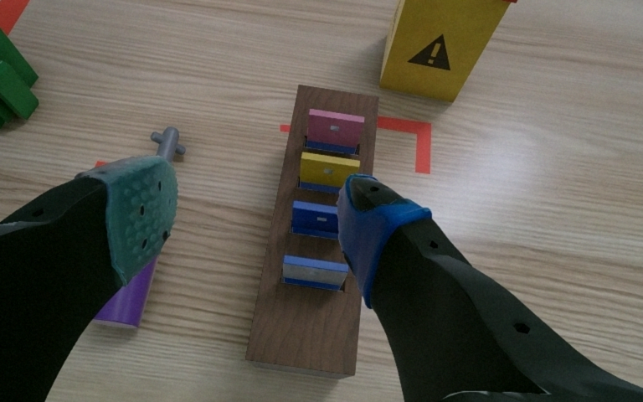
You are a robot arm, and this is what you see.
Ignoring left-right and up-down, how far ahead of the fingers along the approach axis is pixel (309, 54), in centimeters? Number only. 21.3
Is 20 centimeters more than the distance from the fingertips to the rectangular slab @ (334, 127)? Yes
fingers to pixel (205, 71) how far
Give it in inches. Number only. 8.2
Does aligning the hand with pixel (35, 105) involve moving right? No
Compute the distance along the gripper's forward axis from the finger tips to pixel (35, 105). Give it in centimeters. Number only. 15.3
